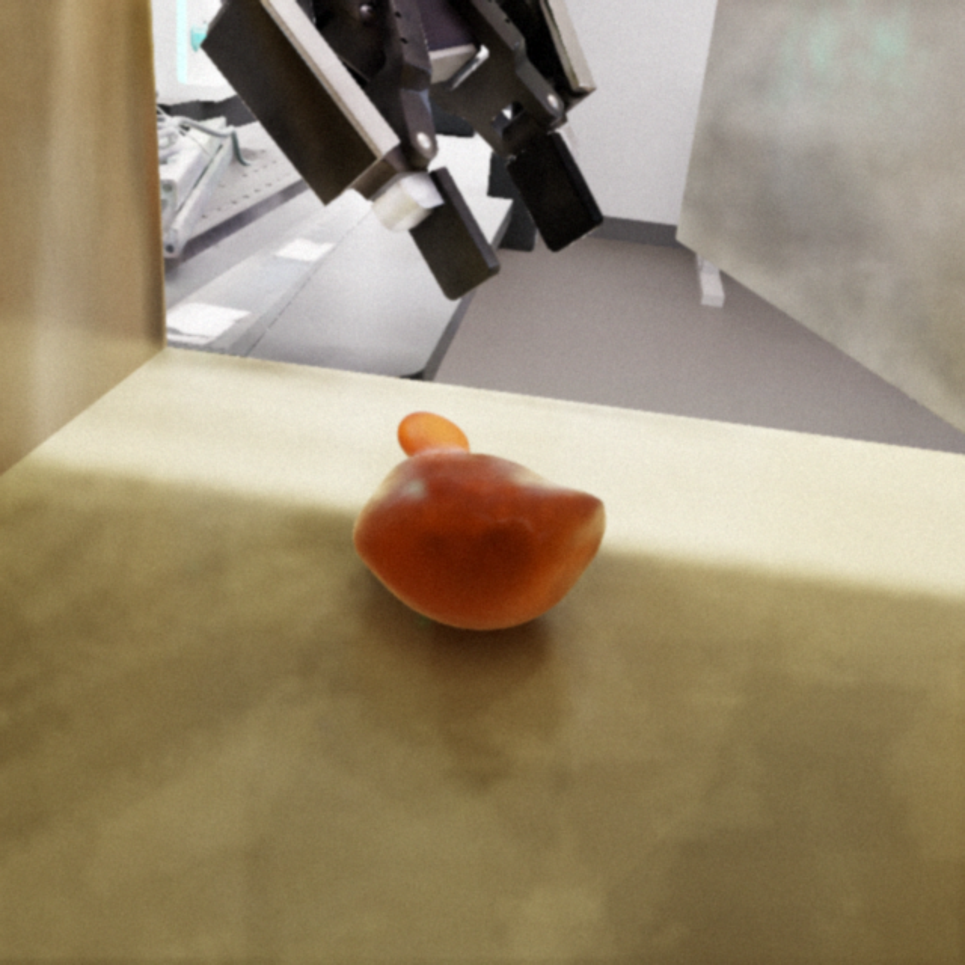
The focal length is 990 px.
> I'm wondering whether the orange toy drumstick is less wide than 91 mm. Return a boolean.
True
